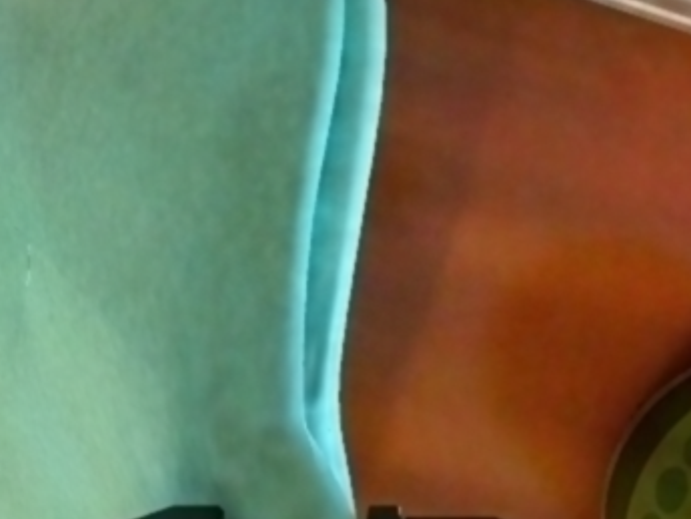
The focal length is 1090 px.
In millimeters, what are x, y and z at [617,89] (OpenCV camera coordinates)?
(35, -22, 142)

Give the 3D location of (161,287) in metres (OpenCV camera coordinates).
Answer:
(-0.014, 0.002, 0.080)

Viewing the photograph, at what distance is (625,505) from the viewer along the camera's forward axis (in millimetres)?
148

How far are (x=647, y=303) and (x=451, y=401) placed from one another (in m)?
0.03

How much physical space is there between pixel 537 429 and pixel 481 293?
0.070 feet

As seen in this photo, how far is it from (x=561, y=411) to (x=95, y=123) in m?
0.09

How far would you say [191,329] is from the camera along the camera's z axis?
0.08 meters

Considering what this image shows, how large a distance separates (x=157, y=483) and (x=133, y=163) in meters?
0.03

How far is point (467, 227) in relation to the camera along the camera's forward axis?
0.14m

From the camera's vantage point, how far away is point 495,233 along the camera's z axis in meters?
0.14

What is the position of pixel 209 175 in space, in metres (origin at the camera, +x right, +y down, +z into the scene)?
(-0.010, -0.006, 0.080)

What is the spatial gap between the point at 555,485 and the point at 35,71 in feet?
0.32

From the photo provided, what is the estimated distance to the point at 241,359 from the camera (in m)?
0.07

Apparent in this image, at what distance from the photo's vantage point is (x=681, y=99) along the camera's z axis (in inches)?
5.66

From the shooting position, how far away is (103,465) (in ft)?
0.30

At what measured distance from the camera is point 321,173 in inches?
3.23

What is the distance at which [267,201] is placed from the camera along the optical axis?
0.256 feet
